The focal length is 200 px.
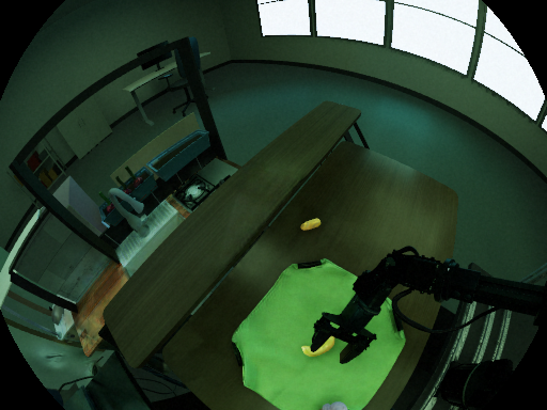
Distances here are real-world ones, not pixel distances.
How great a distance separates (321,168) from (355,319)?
16.48 inches

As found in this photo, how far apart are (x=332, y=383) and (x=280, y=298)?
0.642ft

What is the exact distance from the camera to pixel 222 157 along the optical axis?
87.3 cm

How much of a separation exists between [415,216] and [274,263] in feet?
1.205

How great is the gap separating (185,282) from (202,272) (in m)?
0.032

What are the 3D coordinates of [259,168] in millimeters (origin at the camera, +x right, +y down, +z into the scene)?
(-29, -73, 395)

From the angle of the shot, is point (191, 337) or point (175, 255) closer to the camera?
point (175, 255)

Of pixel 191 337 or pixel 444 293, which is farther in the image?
pixel 191 337

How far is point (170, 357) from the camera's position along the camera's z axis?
0.949ft

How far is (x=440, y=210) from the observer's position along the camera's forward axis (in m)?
0.416

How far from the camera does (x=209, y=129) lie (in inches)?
30.19

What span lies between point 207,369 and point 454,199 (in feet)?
2.477

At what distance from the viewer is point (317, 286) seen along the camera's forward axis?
1.178 ft

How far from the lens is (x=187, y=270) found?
27.8cm

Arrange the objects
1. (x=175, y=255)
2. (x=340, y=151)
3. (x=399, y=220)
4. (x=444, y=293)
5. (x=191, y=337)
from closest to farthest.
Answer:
(x=444, y=293)
(x=175, y=255)
(x=191, y=337)
(x=399, y=220)
(x=340, y=151)

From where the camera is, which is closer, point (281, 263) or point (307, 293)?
point (307, 293)

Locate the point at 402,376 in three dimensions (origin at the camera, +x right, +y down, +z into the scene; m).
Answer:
(0.237, 0.316, 0.219)

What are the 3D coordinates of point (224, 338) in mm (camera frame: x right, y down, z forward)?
(-92, 253, 315)

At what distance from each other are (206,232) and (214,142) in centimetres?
61.6

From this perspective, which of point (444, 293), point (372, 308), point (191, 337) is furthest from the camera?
point (191, 337)

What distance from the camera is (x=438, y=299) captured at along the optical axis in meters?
0.141

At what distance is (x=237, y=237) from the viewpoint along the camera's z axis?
0.305m

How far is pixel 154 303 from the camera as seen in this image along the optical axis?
0.246 m
